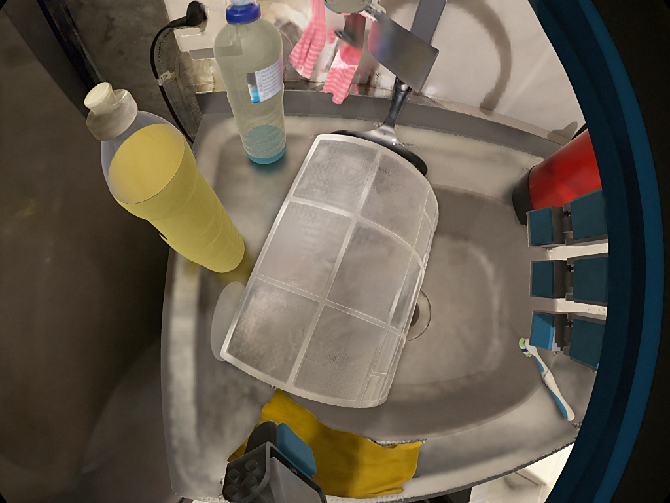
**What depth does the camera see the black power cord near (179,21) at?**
20.3cm

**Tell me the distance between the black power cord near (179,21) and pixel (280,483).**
37.7cm

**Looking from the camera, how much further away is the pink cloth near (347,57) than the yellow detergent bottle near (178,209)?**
6.4cm

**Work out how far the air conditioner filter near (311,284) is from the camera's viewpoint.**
29.1cm

